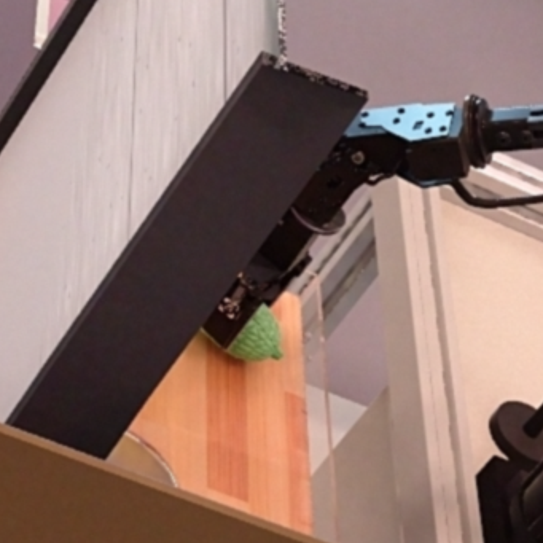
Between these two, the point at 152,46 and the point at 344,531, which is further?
the point at 344,531

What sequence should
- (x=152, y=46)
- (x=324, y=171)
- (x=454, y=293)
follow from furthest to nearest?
1. (x=454, y=293)
2. (x=324, y=171)
3. (x=152, y=46)

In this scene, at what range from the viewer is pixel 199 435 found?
62.11 inches

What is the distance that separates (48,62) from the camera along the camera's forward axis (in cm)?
157.7

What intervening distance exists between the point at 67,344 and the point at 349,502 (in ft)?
2.475

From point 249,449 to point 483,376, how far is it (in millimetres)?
334

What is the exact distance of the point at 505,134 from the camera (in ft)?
4.948

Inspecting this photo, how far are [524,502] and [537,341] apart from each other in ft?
0.977

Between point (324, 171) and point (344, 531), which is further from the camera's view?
point (344, 531)

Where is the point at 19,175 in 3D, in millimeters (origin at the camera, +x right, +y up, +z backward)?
(-161, 61, -1557)

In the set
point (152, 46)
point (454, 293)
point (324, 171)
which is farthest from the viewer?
point (454, 293)

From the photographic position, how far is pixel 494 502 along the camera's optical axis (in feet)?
5.610

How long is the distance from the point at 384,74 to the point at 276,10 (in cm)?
183.0

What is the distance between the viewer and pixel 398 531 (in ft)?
6.267

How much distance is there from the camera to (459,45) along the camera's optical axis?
125.28 inches

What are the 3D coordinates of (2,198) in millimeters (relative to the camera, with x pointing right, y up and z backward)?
(-174, 47, -1577)

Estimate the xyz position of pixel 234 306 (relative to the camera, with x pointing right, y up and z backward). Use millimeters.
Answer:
(-24, -23, -1576)

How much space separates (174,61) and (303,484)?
1.211ft

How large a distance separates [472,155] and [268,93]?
346 millimetres

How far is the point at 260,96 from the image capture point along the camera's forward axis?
46.69 inches

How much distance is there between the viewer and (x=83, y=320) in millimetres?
1281

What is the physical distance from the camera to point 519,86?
10.466 feet
